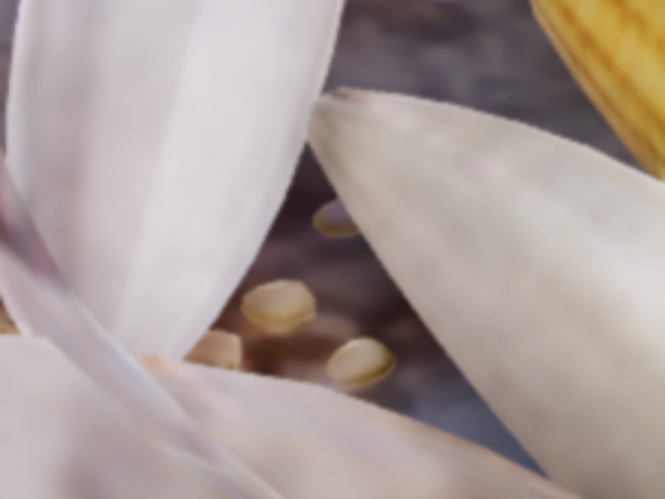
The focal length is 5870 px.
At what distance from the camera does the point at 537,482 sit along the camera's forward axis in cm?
69.9

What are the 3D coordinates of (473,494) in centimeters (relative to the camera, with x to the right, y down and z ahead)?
(1.7, 2.9, 70.4)

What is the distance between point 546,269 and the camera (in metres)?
0.755

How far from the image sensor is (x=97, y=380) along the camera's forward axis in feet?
2.376

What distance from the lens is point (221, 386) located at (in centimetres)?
71.7

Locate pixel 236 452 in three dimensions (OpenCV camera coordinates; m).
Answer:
(-0.012, 0.025, 0.717)

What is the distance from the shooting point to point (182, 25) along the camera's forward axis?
30.93 inches

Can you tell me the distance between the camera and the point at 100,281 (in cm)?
76.1

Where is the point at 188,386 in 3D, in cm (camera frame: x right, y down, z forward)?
(-1.8, 1.7, 71.9)

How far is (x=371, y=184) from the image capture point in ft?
2.584

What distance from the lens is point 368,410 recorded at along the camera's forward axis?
70.9cm

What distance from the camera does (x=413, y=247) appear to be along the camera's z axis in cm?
77.6
